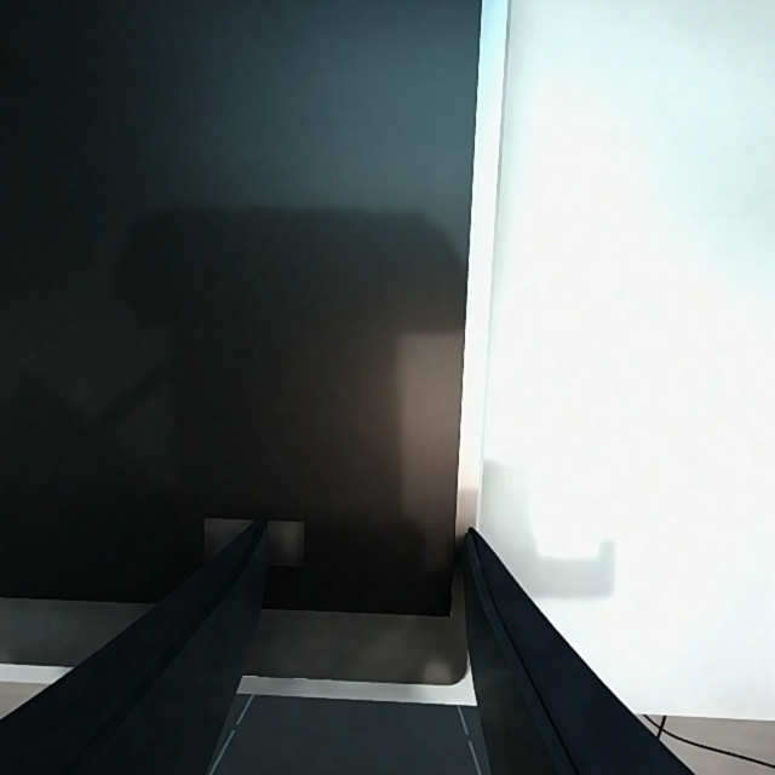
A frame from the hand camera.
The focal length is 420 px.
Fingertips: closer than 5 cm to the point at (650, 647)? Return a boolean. False
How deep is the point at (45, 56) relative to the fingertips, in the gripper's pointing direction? 3.4 cm
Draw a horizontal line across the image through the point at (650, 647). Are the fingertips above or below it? Above
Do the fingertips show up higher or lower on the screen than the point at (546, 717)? Higher
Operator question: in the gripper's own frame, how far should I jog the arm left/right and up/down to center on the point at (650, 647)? Right by 8.6 cm and down by 4.7 cm
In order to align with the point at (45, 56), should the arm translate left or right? Left
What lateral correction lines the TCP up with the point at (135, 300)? Left by 5.5 cm
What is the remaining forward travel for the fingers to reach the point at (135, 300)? 1.7 cm
